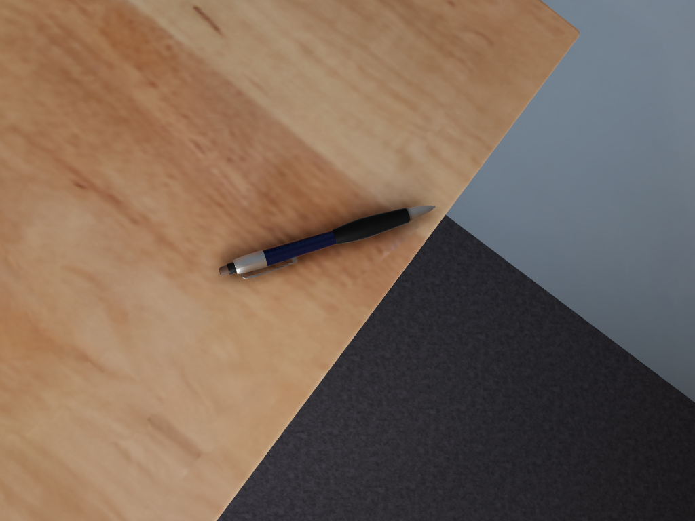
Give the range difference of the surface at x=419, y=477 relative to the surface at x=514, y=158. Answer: 20 centimetres.
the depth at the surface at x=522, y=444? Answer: 141 centimetres.
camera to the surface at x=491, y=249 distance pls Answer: 146 centimetres.
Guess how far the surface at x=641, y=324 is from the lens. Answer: 134 centimetres.
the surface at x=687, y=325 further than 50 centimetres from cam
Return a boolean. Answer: True
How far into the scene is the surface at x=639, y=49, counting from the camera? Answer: 86 centimetres.
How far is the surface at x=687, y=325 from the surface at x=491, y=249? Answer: 30 centimetres.
